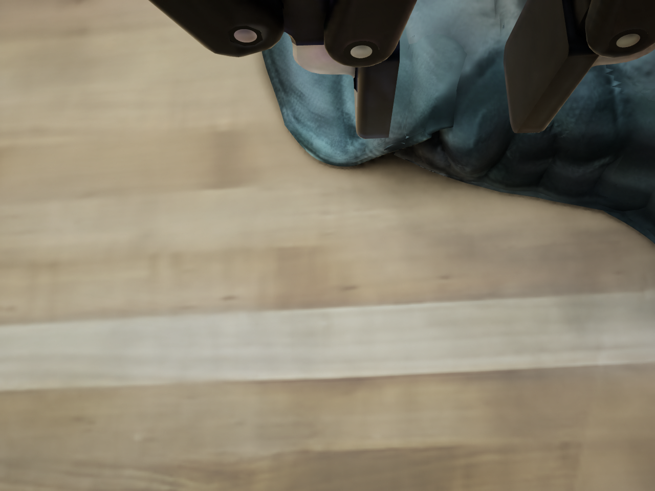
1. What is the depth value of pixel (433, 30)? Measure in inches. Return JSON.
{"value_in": 10.5}
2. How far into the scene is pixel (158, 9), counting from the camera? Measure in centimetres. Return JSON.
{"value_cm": 32.9}
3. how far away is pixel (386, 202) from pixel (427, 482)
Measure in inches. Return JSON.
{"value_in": 4.2}
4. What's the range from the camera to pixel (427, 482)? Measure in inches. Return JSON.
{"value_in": 10.3}
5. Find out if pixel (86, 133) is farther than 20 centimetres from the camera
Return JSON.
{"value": true}
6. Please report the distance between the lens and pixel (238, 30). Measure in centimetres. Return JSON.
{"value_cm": 11.2}
